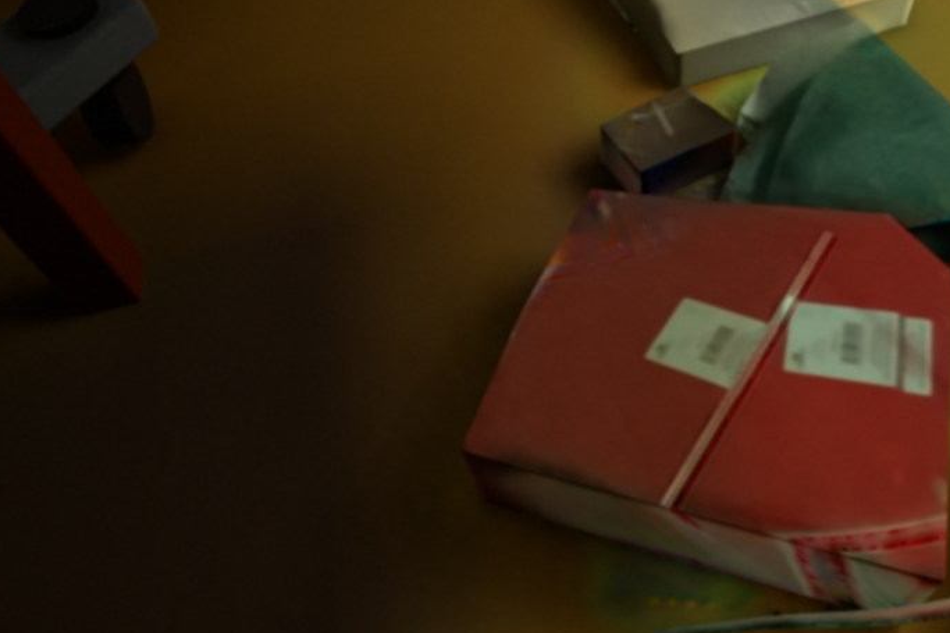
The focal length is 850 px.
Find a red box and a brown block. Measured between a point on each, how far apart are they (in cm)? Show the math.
Red box: pixel (611, 340), depth: about 47.1 cm
Brown block: pixel (668, 152), depth: about 59.7 cm
Difference in the image plane: about 12.8 cm
Depth difference = 59.7 - 47.1 = 12.6 cm
Straight-line distance = sqrt(difference in the image plane^2 + depth difference^2) = sqrt(12.8^2 + 12.6^2) = 18.0 cm
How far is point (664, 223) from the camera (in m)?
0.516
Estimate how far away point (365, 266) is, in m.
0.617
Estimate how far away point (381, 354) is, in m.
0.570
